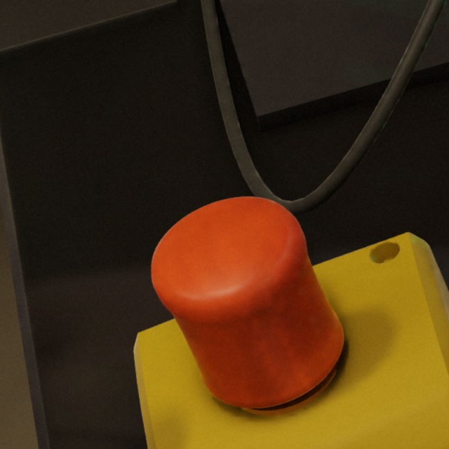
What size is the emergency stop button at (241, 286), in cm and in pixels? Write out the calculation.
True span ~ 5.1 cm
Endpoints: (202, 207), (297, 397)
Span in pixels = sqrt((297 - 202)**2 + (397 - 207)**2) = 212 px
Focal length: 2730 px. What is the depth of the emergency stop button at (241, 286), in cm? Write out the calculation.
Depth = focal length * true span / span in pixels = 2730 * 5.1 / 212 = 65.7 cm
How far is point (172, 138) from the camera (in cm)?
84.8
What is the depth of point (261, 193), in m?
0.79
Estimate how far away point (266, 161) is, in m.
0.83
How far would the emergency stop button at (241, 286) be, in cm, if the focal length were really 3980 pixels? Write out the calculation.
Depth = focal length * true span / span in pixels = 3980 * 5.1 / 212 = 95.7 cm
